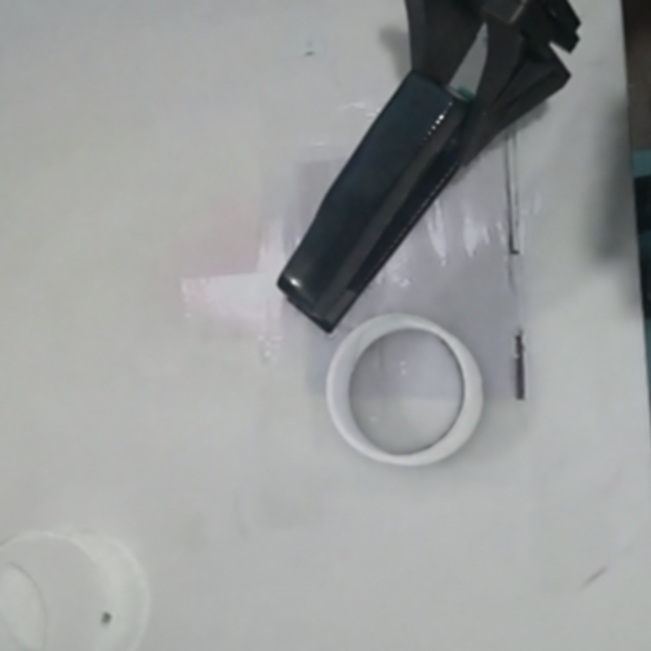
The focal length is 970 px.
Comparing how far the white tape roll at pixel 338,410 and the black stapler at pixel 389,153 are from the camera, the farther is the white tape roll.
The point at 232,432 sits 684 millimetres from the camera.
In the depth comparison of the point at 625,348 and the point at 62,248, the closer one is the point at 625,348.
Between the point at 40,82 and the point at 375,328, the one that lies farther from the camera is the point at 40,82.
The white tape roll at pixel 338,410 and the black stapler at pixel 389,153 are 178 millimetres apart.
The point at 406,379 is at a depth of 649 millimetres.
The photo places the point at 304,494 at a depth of 659 millimetres.
